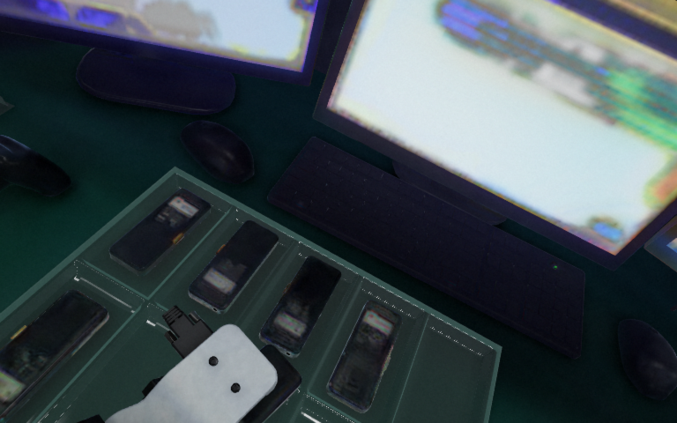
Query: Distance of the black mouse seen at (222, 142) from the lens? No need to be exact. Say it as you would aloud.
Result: Twenty-two inches
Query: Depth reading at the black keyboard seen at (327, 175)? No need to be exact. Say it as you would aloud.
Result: Twenty-three inches
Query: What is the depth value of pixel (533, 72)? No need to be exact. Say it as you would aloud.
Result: Eighteen inches
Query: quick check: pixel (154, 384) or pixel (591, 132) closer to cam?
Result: Pixel (154, 384)
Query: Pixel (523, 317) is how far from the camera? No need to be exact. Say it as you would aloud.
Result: Twenty-one inches
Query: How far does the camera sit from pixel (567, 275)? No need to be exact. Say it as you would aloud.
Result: Twenty-three inches
